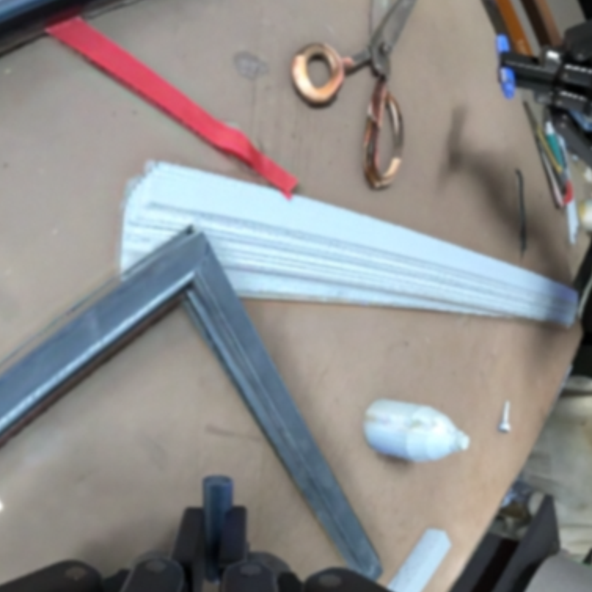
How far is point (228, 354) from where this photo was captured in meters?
0.260

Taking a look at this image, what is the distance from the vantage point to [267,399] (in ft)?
0.894

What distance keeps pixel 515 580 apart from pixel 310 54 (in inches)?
23.37

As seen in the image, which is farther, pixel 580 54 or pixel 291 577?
pixel 580 54

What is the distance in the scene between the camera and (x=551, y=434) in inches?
42.71

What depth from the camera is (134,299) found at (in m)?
0.222

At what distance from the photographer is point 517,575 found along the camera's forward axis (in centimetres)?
51.6

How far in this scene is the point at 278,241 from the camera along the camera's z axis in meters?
0.293

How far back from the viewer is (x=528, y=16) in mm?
600

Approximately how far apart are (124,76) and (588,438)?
117.6 cm

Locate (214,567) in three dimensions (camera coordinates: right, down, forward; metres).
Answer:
(-0.024, 0.084, 0.141)

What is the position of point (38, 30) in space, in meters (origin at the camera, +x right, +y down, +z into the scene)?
(-0.118, -0.129, 0.200)

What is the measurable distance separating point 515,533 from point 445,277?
1.350 metres

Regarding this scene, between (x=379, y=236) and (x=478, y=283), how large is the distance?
0.445ft

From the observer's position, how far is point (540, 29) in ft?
1.969
